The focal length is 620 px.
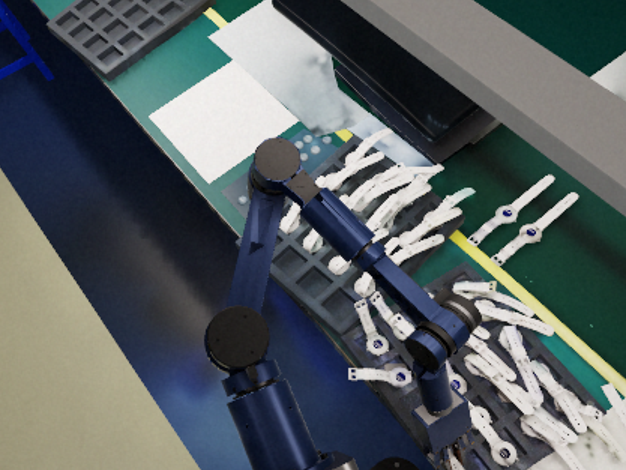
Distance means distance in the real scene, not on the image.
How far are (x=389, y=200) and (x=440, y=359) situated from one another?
625mm

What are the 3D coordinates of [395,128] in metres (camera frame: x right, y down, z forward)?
(0.202, -0.266, 1.621)

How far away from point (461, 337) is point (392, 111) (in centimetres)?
85.7

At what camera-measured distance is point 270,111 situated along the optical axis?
168.6 centimetres

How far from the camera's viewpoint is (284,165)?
0.96 metres

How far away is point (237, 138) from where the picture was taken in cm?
164.8

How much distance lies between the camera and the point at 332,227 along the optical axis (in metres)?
0.94

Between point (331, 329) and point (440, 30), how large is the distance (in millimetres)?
846

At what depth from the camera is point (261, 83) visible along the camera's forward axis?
1.73 metres

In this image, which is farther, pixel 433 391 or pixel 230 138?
pixel 230 138

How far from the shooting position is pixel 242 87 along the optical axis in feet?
5.68

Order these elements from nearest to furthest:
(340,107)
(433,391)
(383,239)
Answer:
(433,391)
(383,239)
(340,107)

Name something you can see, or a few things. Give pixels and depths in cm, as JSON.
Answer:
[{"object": "white paper", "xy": [203, 125], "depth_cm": 167.7}, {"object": "whitish sheet", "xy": [287, 74], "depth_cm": 174.4}]

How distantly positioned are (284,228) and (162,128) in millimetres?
484

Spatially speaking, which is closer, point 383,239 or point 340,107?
point 383,239

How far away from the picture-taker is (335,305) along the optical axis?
4.588 feet

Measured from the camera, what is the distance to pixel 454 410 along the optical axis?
1.01 metres

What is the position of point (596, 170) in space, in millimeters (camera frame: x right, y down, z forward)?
(229, -52, 549)
